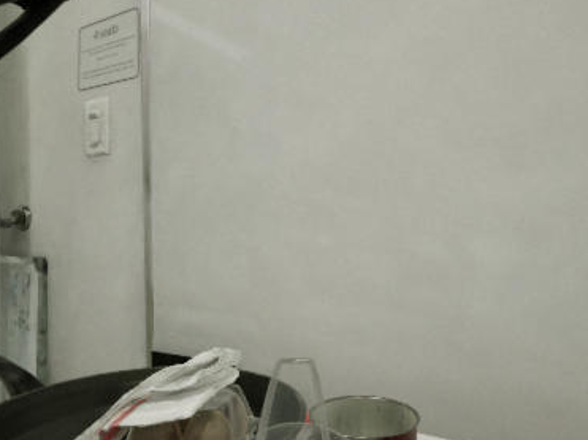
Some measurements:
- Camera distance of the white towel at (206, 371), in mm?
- 408 millimeters
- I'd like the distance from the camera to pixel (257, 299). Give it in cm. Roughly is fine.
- 78 centimeters
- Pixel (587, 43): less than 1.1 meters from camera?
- yes
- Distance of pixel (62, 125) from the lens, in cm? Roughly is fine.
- 108 centimeters
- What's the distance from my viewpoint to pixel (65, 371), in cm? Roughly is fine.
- 106 centimeters
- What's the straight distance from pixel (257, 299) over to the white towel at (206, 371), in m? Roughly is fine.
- 0.37 meters
